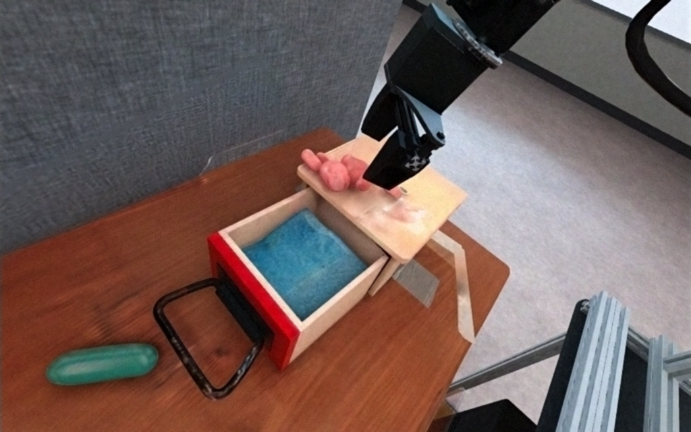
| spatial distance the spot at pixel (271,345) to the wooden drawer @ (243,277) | 3 in |
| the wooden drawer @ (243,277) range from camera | 10 in |
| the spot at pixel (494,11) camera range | 6 in |
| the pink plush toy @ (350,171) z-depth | 12 in |
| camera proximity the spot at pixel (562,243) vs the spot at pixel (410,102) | The spot at pixel (410,102) |
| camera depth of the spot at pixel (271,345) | 11 in |
